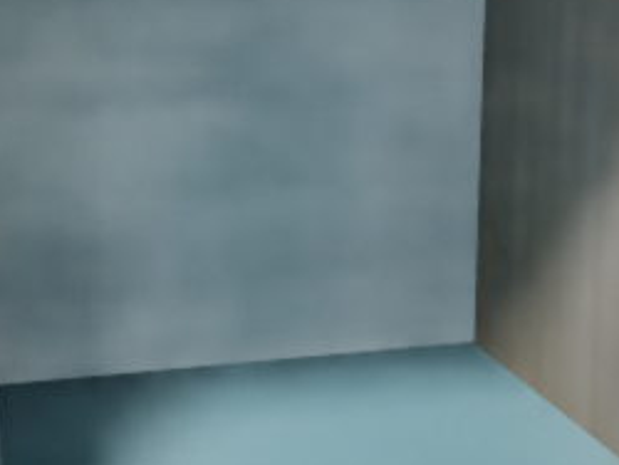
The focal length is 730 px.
Between the spot at pixel (350, 434) and the spot at pixel (471, 295), the one lying at greater depth is the spot at pixel (471, 295).
The distance between the lens and the spot at pixel (137, 387) is 23.6 centimetres.
As the crow flies, the spot at pixel (137, 387) to the spot at pixel (350, 434) is 7.2 centimetres.
Comparing the spot at pixel (194, 55) and the spot at pixel (441, 337), the more distant object is the spot at pixel (441, 337).
The range from the camera to the spot at pixel (575, 132) is 20.5 centimetres.
The distance between the lens and the spot at pixel (174, 45) is 22.5 centimetres.
Measured in 3D, the distance from the spot at pixel (441, 337) to the spot at pixel (194, 55) is 13.3 centimetres.
Going straight from the spot at pixel (471, 295) to the spot at pixel (174, 45) covers 13.7 centimetres.
